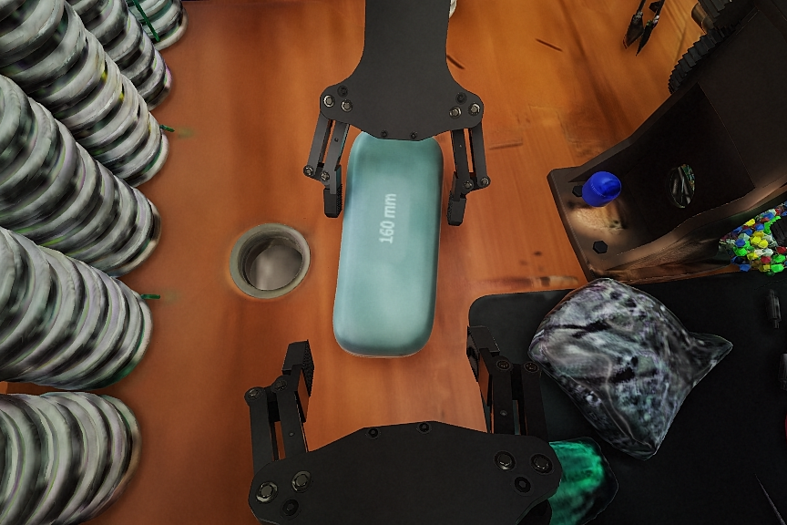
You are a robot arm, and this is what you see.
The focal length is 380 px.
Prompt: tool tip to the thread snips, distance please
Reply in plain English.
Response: It's 36.7 centimeters.

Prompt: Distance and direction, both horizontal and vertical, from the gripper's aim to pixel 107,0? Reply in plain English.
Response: It needs 17.6 centimeters left and 14.6 centimeters up.

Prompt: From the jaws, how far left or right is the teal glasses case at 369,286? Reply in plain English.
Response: Something like 0.8 centimeters left.

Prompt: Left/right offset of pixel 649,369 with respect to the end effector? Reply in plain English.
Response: Roughly 14.8 centimeters right for pixel 649,369.

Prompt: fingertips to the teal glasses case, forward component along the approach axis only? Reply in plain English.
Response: The teal glasses case: 5.1 centimeters.

